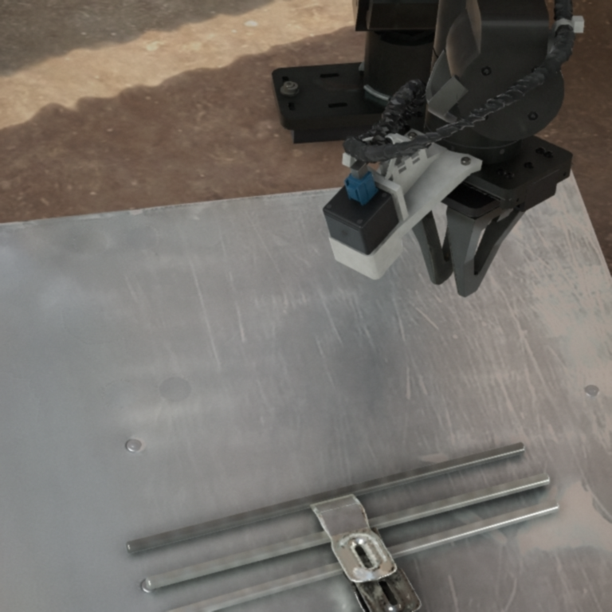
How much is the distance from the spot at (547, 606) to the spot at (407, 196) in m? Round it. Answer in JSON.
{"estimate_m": 0.3}
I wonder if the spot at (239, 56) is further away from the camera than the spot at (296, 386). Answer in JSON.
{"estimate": true}
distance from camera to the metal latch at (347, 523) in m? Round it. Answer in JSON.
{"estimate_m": 1.4}
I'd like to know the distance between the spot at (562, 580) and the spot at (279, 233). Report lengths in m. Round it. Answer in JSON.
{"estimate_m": 0.3}
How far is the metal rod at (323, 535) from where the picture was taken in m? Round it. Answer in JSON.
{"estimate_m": 1.4}
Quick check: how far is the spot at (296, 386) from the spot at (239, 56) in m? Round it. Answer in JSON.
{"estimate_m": 0.5}
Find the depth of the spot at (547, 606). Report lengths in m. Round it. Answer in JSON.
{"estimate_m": 1.4}
